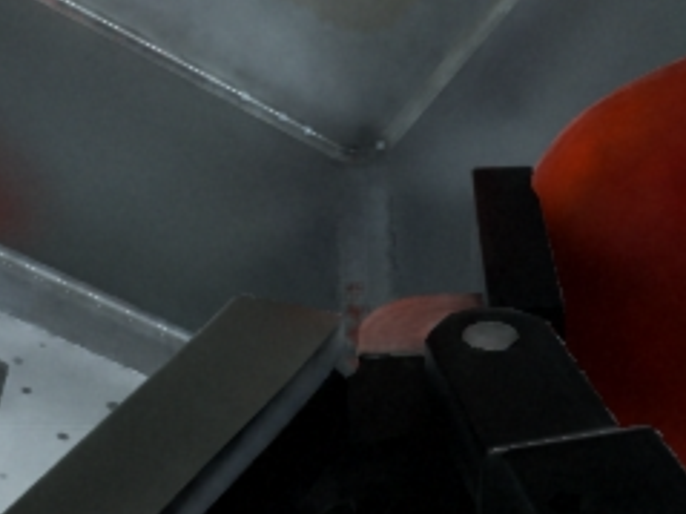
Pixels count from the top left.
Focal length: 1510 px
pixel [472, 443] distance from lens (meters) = 0.110
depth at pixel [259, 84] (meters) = 0.326
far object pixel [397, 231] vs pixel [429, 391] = pixel [397, 231]
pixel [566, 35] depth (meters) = 0.287
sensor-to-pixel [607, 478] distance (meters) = 0.097
